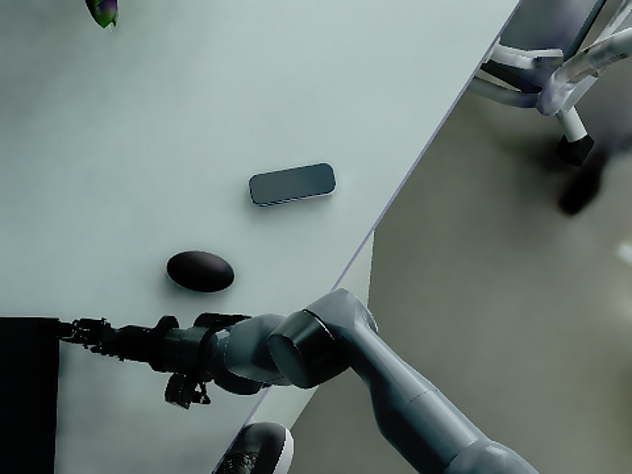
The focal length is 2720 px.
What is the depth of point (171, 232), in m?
3.888
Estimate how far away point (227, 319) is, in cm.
370.6
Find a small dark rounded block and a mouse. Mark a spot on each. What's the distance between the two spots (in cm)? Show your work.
Small dark rounded block: pixel (277, 183), depth ≈ 388.7 cm
Mouse: pixel (212, 275), depth ≈ 383.5 cm
Offset across the image ≈ 16.0 cm
Depth offset = 388.7 - 383.5 = 5.2 cm
Distance = sqrt(offset across the image^2 + depth offset^2) = sqrt(16.0^2 + 5.2^2) = 16.8 cm
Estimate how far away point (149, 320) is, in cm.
385.2
